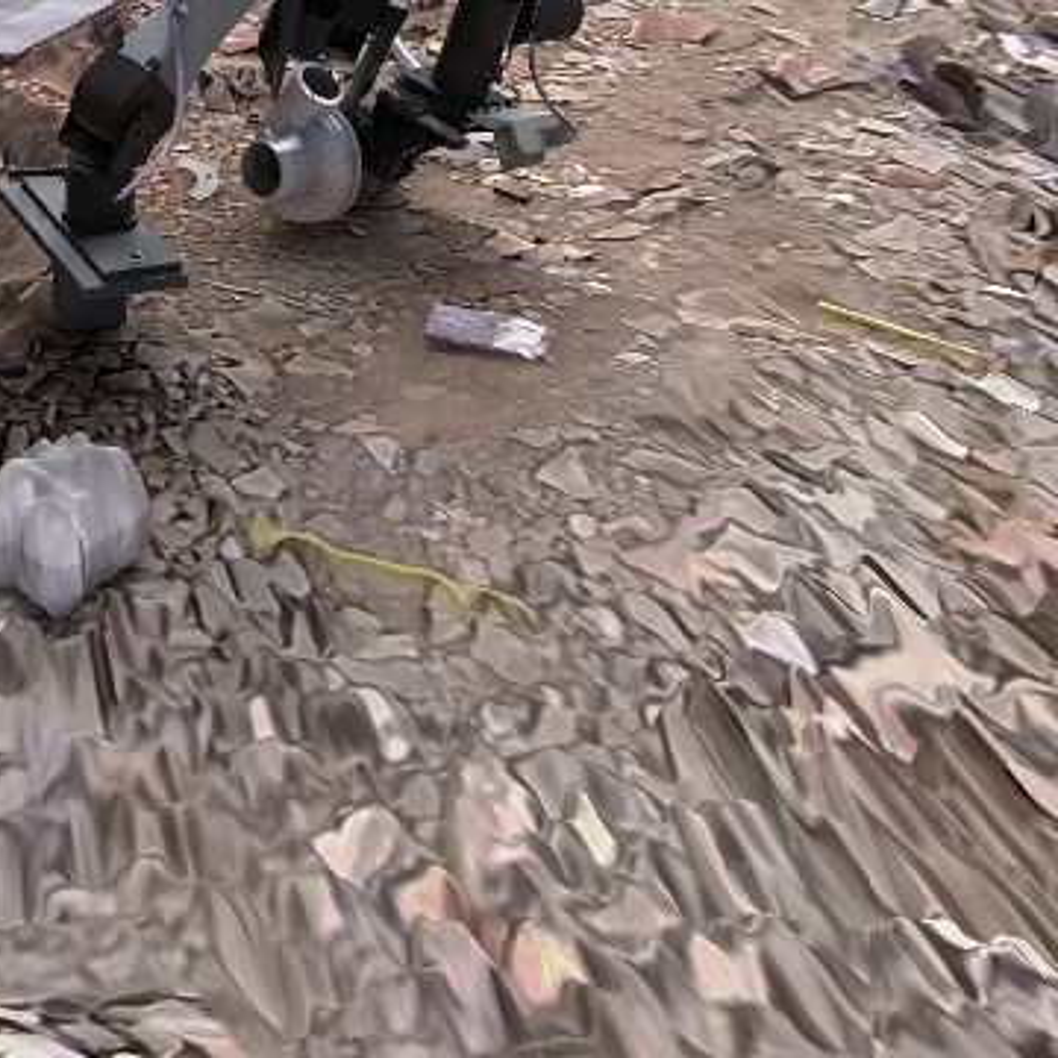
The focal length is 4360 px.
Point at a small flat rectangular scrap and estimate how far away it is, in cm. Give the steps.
Pixel: (471, 333)
Edge pixels: (429, 321), (555, 342)
Size in the image = √((555 − 429)² + (342 − 321)²) = 128 px
Actual size ≈ 11.6 cm
Depth = focal length × actual size / size in the image = 4360 × 11.6 / 128 = 395.1 cm
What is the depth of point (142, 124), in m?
3.801
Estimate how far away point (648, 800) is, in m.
3.266
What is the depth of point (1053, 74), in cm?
445.6
